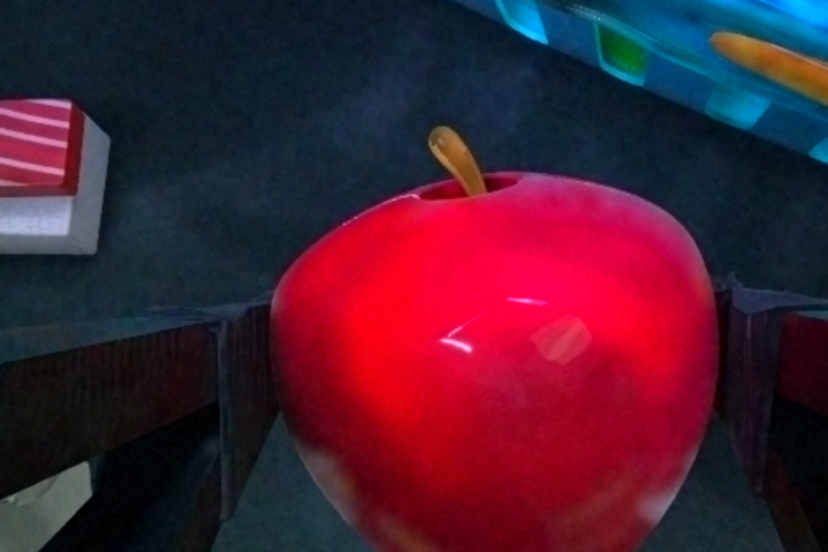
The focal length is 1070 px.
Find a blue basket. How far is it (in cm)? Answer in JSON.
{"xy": [806, 83], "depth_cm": 19.9}
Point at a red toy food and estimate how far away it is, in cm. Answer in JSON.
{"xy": [481, 324], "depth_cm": 10.9}
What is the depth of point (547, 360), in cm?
11.0
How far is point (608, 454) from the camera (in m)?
0.114
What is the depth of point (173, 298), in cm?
31.2
